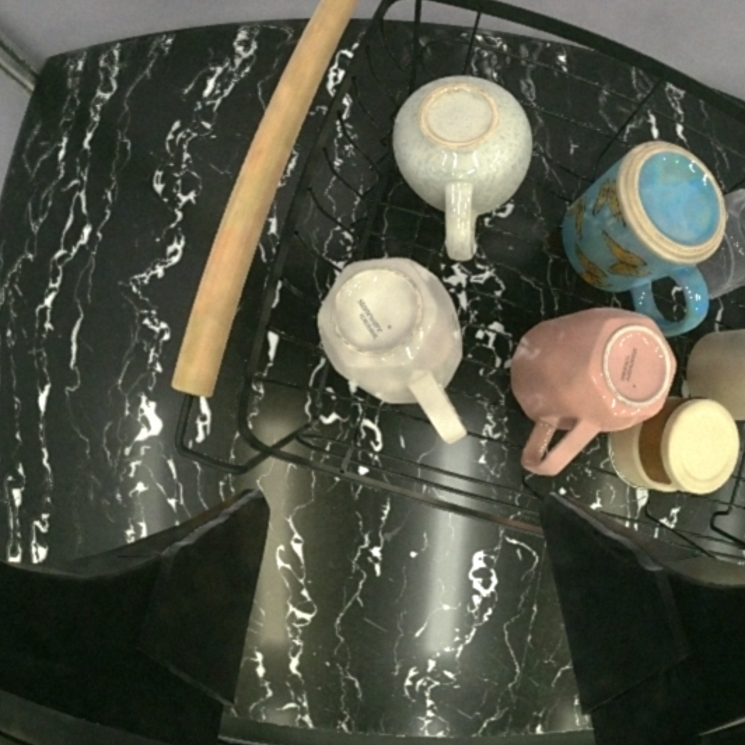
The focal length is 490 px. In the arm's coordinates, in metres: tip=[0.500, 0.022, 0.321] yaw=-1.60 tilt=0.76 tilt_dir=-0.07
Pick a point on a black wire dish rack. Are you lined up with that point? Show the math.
Black wire dish rack: at (220, 262)
Spot straight below the gripper: (395, 426)
Gap right in the picture ≈ -0.074 m
Gap up in the picture ≈ 0.083 m
Picture right, in the arm's axes = (cos(yaw), sin(yaw)) = (cos(-1.60), sin(-1.60)) = (-0.029, -1.000)
Picture up, in the arm's axes = (-sin(yaw), cos(yaw)) = (1.000, -0.029)
Move = gap right × picture right + gap up × picture up = -0.074 × (-0.029, -1.000) + 0.083 × (1.000, -0.029) = (0.085, 0.072) m
New position = tip + move = (0.500, 0.022) + (0.085, 0.072) = (0.585, 0.094) m
Distance to move = √(0.085² + 0.072²) = 0.111 m
Lined up (within 0.02 m)? 0.111 ≥ 0.02, so no
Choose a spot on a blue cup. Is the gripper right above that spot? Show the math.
Blue cup: at (664, 228)
Spot straight below the gripper: (395, 426)
Gap right in the picture ≈ 0.164 m
Gap up in the picture ≈ 0.129 m
Picture right, in the arm's axes = (cos(yaw), sin(yaw)) = (cos(-1.60), sin(-1.60)) = (-0.029, -1.000)
Picture up, in the arm's axes = (-sin(yaw), cos(yaw)) = (1.000, -0.029)
Move = gap right × picture right + gap up × picture up = 0.164 × (-0.029, -1.000) + 0.129 × (1.000, -0.029) = (0.124, -0.168) m
New position = tip + move = (0.500, 0.022) + (0.124, -0.168) = (0.624, -0.146) m
Distance to move = √(0.124² + (-0.168)²) = 0.209 m
Lined up (within 0.02 m)? 0.209 ≥ 0.02, so no
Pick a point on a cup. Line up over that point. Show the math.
Cup: at (685, 440)
Spot straight below the gripper: (395, 426)
Gap right in the picture ≈ 0.191 m
Gap up in the picture ≈ -0.004 m
Picture right, in the arm's axes = (cos(yaw), sin(yaw)) = (cos(-1.60), sin(-1.60)) = (-0.029, -1.000)
Picture up, in the arm's axes = (-sin(yaw), cos(yaw)) = (1.000, -0.029)
Move = gap right × picture right + gap up × picture up = 0.191 × (-0.029, -1.000) + (-0.004) × (1.000, -0.029) = (-0.010, -0.191) m
New position = tip + move = (0.500, 0.022) + (-0.010, -0.191) = (0.490, -0.169) m
Distance to move = √((-0.010)² + (-0.191)²) = 0.191 m
Already lined up (within 0.02 m)? 0.191 ≥ 0.02, so no
